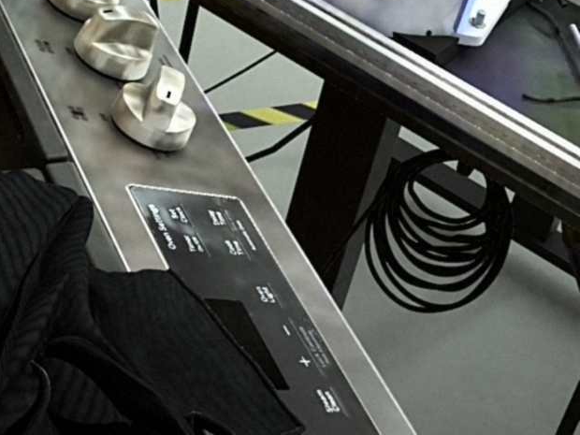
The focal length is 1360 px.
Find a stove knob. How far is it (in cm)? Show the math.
Position in the image: (163, 108)
Endpoints: (138, 145), (176, 70)
Apparent size = sqrt((176 - 138)^2 + (145 - 70)^2) = 84 px
True size: about 5.3 cm
Depth = focal length * true size / apparent size = 1360 * 5.3 / 84 = 85.8 cm
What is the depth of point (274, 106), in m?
2.53
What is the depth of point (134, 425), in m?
0.56
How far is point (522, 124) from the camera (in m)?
1.09
